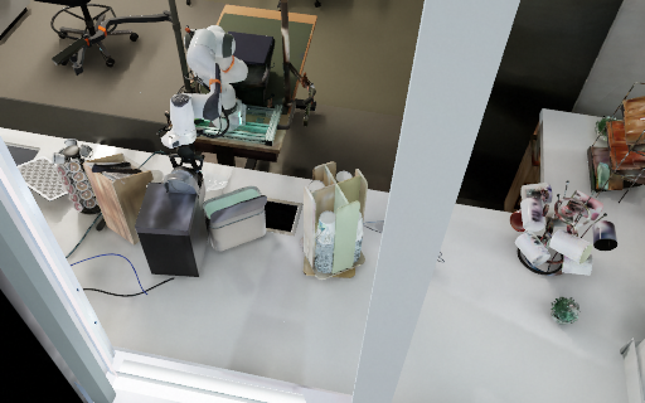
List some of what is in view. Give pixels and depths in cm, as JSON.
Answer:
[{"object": "snack rack", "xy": [607, 175], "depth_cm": 284.1}, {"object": "container", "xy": [236, 226], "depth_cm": 248.2}, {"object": "wooden cup dispenser", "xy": [324, 198], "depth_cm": 224.4}, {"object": "wooden condiment organizer", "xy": [121, 210], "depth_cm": 239.7}]

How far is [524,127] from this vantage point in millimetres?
3381

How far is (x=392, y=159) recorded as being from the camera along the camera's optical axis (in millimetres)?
4147

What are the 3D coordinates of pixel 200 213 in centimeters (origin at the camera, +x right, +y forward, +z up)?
(-49.2, 244.0, -4.8)

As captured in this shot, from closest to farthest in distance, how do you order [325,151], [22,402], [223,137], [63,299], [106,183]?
[63,299] → [22,402] → [106,183] → [223,137] → [325,151]

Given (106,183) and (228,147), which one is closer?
(106,183)

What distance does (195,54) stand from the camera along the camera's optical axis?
2.393 metres

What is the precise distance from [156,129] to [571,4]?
2.761 meters

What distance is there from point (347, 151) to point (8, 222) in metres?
3.033

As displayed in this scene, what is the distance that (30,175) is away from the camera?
273.6 cm

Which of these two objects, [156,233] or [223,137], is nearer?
[156,233]

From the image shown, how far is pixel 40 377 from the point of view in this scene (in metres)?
1.846

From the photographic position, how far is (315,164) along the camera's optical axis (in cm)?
409.3

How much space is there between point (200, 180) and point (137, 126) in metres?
2.029

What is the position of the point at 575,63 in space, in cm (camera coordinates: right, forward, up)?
(126.3, 301.3, 69.0)

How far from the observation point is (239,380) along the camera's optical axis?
2105 millimetres

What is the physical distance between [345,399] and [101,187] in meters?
1.234

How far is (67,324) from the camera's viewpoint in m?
1.629
